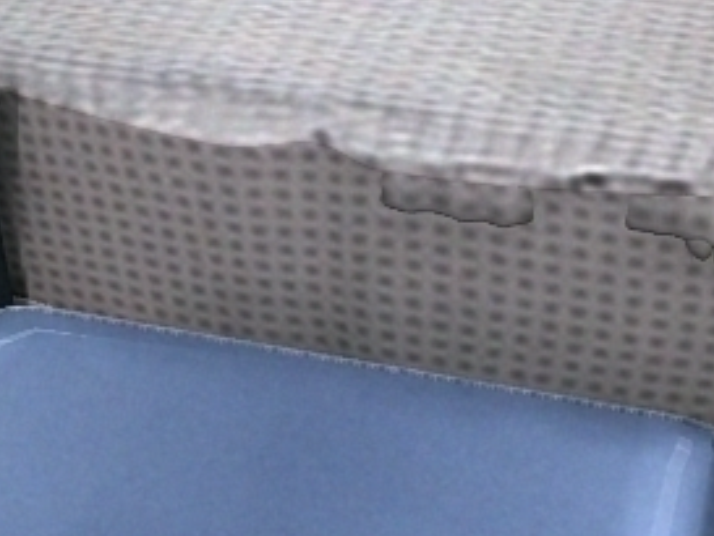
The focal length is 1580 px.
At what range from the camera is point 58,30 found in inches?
21.78

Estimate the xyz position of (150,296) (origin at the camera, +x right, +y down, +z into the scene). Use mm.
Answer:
(-74, 10, 564)

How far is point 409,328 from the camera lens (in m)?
0.530

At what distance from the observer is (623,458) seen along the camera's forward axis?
1.058 ft

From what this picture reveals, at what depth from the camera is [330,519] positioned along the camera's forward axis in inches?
12.16

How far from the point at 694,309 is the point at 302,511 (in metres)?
0.224

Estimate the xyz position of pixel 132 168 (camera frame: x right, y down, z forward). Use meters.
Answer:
(-0.075, -0.033, 0.528)

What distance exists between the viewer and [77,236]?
561mm

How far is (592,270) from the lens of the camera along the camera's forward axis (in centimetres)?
49.7

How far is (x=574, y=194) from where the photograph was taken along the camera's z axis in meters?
0.481

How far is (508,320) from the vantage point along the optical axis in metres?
0.517

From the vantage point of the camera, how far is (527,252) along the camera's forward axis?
19.60 inches

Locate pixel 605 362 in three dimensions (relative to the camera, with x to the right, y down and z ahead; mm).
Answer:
(81, 31, 520)
